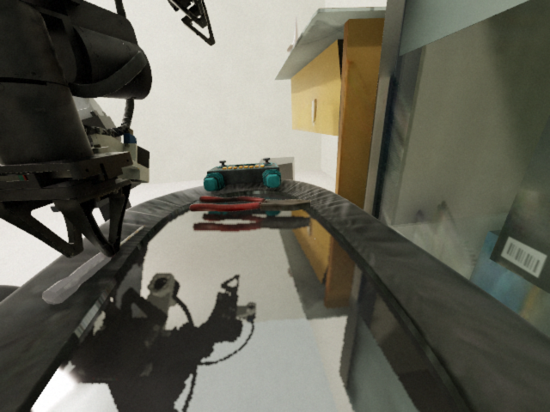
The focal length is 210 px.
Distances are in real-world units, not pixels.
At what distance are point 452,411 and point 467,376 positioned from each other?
21mm

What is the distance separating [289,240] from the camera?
26.4 cm

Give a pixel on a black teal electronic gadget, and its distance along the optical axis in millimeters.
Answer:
(227, 175), 450 millimeters

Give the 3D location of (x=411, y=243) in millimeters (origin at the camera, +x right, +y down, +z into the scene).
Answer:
(154, 42, 233)

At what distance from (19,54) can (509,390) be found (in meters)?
0.36

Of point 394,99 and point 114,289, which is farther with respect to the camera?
point 394,99

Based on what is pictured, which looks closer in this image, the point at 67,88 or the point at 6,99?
the point at 6,99

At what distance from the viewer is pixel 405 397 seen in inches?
4.44

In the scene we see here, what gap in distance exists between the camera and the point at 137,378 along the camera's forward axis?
129mm

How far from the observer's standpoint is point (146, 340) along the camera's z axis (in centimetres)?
15.2

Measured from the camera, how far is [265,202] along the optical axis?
33.6 centimetres

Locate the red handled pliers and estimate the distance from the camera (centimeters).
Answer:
(285, 203), 32.7 centimeters

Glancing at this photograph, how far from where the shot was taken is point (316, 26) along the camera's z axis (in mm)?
340

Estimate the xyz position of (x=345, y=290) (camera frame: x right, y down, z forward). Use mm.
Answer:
(62, 75, 184)

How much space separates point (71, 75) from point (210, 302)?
0.23 meters

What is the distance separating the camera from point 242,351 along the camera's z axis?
0.462 feet

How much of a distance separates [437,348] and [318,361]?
0.07 m

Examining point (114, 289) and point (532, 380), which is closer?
point (532, 380)

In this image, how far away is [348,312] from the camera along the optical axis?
16.3cm
